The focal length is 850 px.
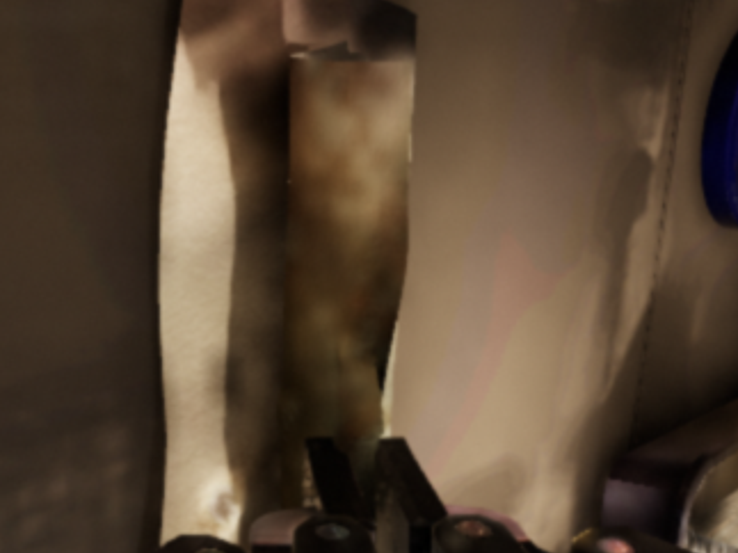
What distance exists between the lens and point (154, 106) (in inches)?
6.72

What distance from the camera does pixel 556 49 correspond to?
0.275 m

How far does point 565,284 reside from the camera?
0.999 ft

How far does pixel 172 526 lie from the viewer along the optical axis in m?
0.185

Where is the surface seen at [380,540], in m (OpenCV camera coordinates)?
(0.001, 0.049, 0.157)

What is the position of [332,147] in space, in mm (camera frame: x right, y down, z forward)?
(-9, -26, 178)

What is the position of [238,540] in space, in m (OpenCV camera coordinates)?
(-0.032, 0.065, 0.203)

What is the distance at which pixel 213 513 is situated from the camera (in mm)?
194

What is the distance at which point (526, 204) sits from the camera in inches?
10.94

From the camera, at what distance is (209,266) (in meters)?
0.184

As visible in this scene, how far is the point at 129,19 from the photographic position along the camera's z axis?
163mm

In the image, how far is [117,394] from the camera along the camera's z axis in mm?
174
